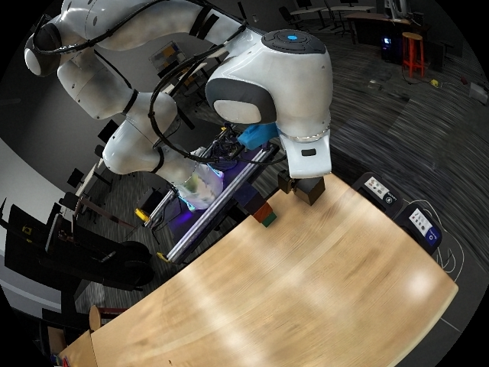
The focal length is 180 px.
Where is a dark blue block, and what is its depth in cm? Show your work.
Position in the image: (247, 200)
Edge pixels: (239, 187), (259, 208)
Span in the image = √((259 − 239)² + (208 − 187)²) = 29 px
True span ≈ 6.9 cm
Distance from the camera = focal length × true span / span in the image = 180 × 6.9 / 29 = 42.8 cm
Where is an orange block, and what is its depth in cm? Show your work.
Position in the image: (260, 215)
Edge pixels: (256, 220), (270, 205)
Span in the image = √((270 − 256)² + (220 − 205)²) = 21 px
True span ≈ 5.1 cm
Distance from the camera = focal length × true span / span in the image = 180 × 5.1 / 21 = 43.7 cm
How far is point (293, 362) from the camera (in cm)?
26.4
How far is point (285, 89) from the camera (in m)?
0.18
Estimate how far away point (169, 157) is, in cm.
46.4
